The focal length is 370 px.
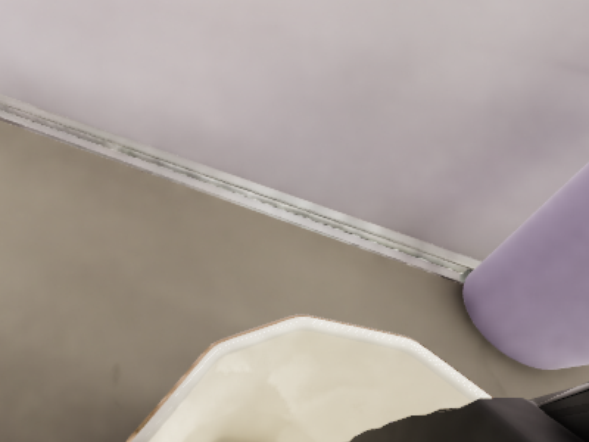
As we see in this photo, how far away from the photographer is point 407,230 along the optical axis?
327 millimetres

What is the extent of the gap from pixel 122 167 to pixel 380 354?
20.3 cm

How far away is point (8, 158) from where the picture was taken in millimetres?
202

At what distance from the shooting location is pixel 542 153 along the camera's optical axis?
258 mm

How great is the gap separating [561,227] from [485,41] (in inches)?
3.84

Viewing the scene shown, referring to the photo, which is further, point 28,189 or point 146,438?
point 28,189

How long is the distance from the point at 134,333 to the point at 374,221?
216 millimetres

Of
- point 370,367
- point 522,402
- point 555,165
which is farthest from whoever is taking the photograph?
point 555,165

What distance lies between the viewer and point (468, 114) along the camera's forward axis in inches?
9.65

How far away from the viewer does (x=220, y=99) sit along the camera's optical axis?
0.260 m

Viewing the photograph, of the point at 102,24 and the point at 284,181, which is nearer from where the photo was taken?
the point at 102,24

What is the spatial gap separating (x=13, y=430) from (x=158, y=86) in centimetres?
23.1

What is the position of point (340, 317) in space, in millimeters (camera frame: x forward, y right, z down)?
(213, 19, 53)

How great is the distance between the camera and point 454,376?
0.085m

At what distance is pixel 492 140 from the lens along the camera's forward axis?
0.840 ft

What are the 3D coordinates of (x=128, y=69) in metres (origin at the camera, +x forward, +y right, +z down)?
(0.251, -0.127, -0.113)

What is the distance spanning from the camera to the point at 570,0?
0.653ft

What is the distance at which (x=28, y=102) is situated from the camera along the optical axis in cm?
28.9

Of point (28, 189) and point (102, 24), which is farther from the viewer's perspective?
point (102, 24)

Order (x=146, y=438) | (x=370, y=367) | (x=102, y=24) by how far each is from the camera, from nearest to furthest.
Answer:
1. (x=146, y=438)
2. (x=370, y=367)
3. (x=102, y=24)

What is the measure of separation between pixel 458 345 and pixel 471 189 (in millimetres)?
110

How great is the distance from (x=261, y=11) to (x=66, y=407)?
0.754 ft

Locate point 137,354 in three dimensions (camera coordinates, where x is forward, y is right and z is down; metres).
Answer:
(0.165, -0.078, 0.065)
